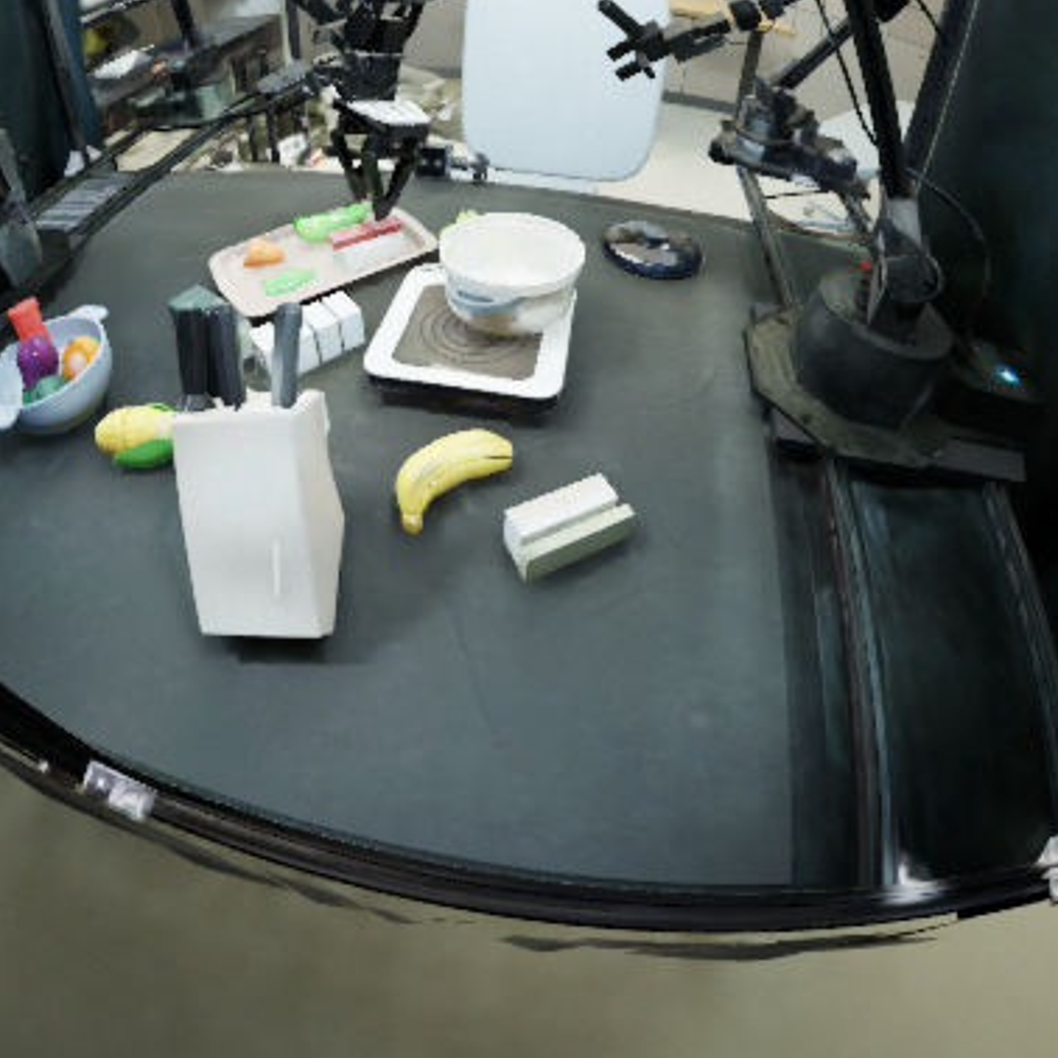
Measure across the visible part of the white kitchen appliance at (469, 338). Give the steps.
True size ~ 15.4 cm
Edges: (381, 324), (568, 354)
Apparent size = sqrt((568 - 381)**2 + (354 - 324)**2) = 189 px
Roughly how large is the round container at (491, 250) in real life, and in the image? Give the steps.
True size ~ 10.1 cm
Edges: (445, 274), (578, 274)
Apparent size = 578 - 445 = 133 px
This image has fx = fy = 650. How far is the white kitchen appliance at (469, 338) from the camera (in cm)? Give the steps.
Distance = focal length * true size / apparent size = 650 * 15.4 / 189 = 53.0 cm
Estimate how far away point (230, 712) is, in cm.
32.6
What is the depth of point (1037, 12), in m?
0.370
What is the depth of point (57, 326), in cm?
48.5
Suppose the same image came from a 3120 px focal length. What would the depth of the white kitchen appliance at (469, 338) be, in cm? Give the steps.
Distance = focal length * true size / apparent size = 3120 * 15.4 / 189 = 254.2 cm
